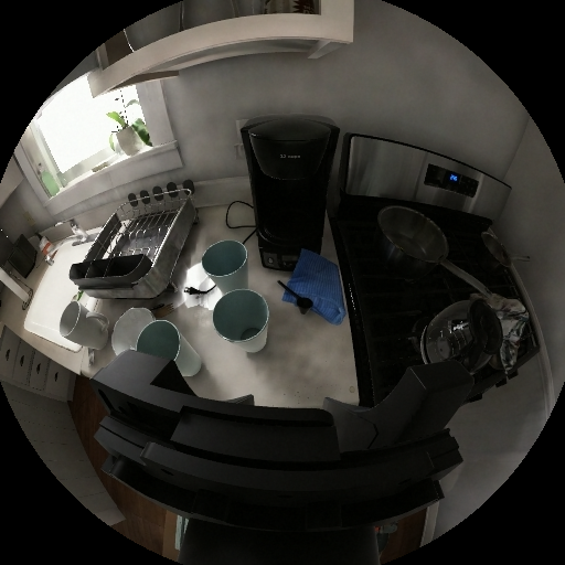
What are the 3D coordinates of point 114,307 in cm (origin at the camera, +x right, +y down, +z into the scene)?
(-48.8, 7.2, 45.5)

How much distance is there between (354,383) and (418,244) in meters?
0.41

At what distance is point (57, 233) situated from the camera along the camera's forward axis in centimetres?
67.4

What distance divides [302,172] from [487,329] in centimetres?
44.7

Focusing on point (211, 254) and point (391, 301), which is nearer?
point (211, 254)

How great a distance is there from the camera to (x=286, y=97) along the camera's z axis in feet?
1.31

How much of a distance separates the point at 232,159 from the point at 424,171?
582 millimetres

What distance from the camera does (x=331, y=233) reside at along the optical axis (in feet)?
1.91

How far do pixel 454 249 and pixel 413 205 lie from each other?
0.20m

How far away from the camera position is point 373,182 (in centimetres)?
47.0

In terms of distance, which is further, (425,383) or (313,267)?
(313,267)

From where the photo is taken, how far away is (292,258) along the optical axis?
1.577 ft

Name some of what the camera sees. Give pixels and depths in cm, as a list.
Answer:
- silver dish rack (155, 243): 56.1 cm
- blue cloth (326, 280): 48.8 cm
- black coffee maker (276, 170): 34.4 cm
- cutlery caddy (91, 276): 34.6 cm
- stove (374, 359): 34.5 cm
- white mug (72, 320): 33.0 cm

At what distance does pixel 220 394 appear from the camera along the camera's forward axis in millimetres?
349

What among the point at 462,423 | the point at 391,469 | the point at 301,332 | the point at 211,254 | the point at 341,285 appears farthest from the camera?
the point at 462,423

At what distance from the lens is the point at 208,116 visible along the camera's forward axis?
0.43m

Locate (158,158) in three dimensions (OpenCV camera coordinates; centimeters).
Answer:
(-41.0, -41.0, 50.7)

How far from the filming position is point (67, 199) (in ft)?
1.74
